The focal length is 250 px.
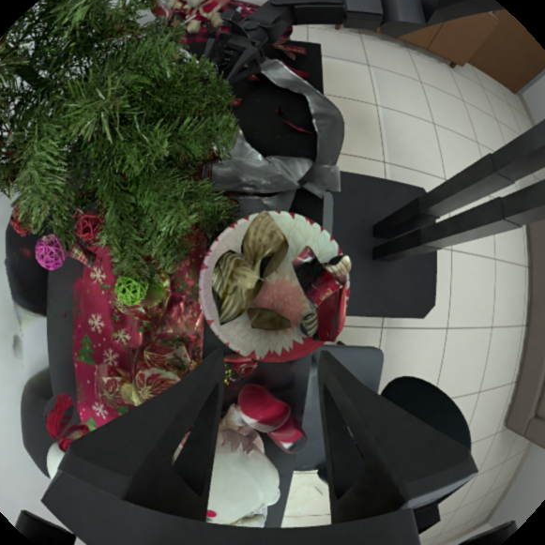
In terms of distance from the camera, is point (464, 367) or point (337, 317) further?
point (464, 367)

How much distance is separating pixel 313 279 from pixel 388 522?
0.171m

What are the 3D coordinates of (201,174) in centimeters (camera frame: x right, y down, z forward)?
(-13.4, -18.5, 42.7)

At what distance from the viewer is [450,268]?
47.10 inches

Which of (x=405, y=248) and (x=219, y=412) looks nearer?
(x=219, y=412)

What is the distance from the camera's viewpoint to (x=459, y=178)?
16.42 inches

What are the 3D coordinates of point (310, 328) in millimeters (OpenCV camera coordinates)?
(39, 57, 242)

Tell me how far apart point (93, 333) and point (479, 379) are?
203.8 cm

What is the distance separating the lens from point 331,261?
240mm

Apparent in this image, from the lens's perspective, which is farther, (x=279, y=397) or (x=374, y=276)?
(x=374, y=276)

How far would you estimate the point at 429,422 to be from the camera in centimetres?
46.7

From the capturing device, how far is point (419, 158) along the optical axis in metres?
1.240

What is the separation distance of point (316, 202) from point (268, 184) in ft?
0.315

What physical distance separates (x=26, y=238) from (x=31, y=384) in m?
0.356

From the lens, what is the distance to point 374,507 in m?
0.034

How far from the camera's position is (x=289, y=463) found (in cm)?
39.6

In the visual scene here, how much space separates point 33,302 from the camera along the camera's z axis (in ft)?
1.276

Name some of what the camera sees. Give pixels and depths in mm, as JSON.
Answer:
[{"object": "gold striped ribbon bow", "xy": [232, 269], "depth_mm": 221}, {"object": "pink wicker ball", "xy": [57, 251], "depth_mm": 217}]
